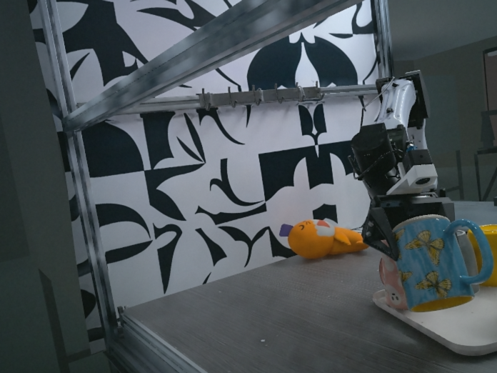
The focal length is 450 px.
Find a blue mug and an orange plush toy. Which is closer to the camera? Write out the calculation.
Blue mug: at (435, 281), depth ≈ 57.8 cm
Orange plush toy: at (323, 242), depth ≈ 115.1 cm
Compare the depths: 57.8 < 115.1
Closer: blue mug
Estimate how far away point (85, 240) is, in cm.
99.3
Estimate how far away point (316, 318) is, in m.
0.785
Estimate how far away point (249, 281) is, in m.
1.067
